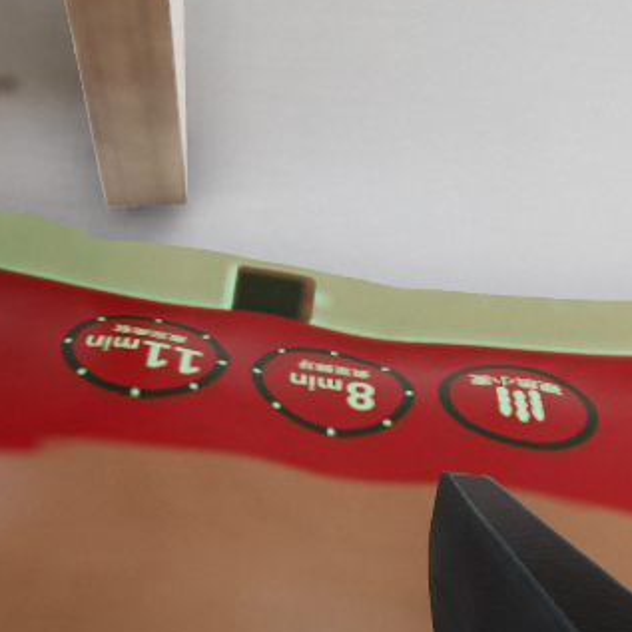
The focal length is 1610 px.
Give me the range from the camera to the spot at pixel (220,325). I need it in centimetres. 23.0 cm
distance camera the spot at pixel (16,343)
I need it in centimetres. 21.8 cm
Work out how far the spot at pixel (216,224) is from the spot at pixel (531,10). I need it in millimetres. 71 mm
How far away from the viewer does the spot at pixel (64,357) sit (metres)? 0.216 m
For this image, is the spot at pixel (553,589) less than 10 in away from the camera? yes
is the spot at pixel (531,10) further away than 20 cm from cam yes
